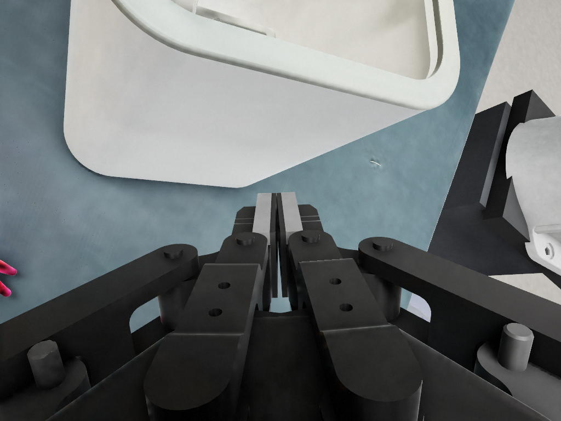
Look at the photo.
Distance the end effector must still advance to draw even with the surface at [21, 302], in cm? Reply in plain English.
About 4.7 cm.
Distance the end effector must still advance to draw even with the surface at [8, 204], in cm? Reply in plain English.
About 7.1 cm.
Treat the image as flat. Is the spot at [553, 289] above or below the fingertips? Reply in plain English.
In the image, the spot at [553, 289] is below the fingertips.
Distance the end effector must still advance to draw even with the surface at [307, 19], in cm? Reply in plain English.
About 14.9 cm.
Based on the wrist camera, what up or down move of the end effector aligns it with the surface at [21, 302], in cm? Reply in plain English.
Moving 6.3 cm down aligns it.
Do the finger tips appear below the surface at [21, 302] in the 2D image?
No.
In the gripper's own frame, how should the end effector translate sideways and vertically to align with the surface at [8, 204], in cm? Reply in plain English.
You'd move 13.9 cm left and 1.8 cm down.
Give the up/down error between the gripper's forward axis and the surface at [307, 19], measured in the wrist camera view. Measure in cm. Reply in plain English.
Shift 7.3 cm up to line up.
